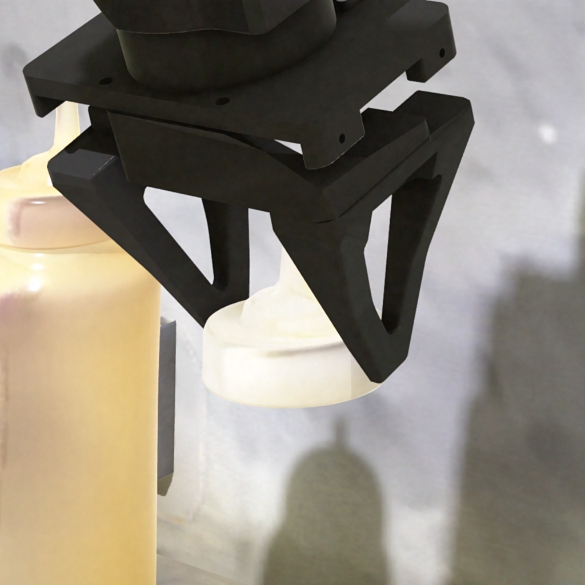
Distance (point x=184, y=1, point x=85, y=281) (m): 0.164
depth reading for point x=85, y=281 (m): 0.631
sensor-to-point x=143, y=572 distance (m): 0.679
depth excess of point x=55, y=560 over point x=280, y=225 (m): 0.148
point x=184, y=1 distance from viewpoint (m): 0.486
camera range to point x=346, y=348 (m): 0.556
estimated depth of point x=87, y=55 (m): 0.541
